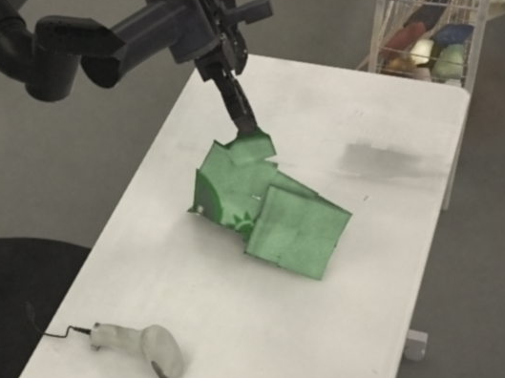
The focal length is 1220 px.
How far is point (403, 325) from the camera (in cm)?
213.6
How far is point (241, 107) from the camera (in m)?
2.097
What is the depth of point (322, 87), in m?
2.707
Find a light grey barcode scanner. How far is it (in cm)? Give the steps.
Pixel: (158, 345)
Edges: (94, 323), (185, 364)
Apparent size = √((185 - 94)² + (364 - 323)²) = 100 px
Real size ≈ 17.0 cm
Distance from the camera = focal length · real size / apparent size = 1220 · 17.0 / 100 = 207.4 cm
